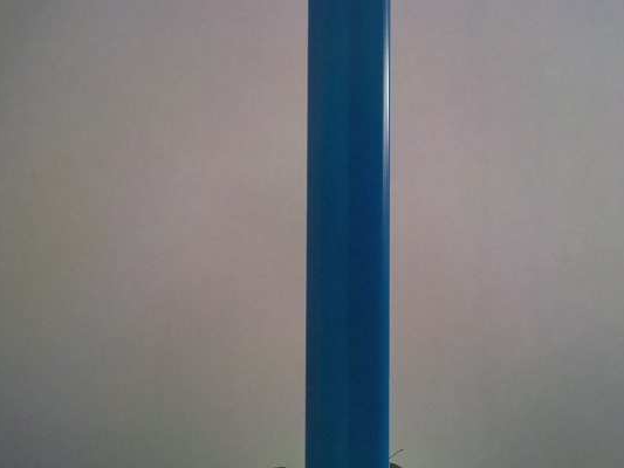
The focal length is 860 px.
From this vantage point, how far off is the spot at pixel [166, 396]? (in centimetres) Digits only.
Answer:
50.9
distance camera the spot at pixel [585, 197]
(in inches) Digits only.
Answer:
20.2
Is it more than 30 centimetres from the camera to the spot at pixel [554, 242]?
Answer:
Yes.
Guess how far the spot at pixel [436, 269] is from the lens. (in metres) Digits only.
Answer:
0.512
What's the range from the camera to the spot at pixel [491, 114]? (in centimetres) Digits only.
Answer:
51.5
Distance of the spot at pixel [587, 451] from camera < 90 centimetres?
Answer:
Yes.
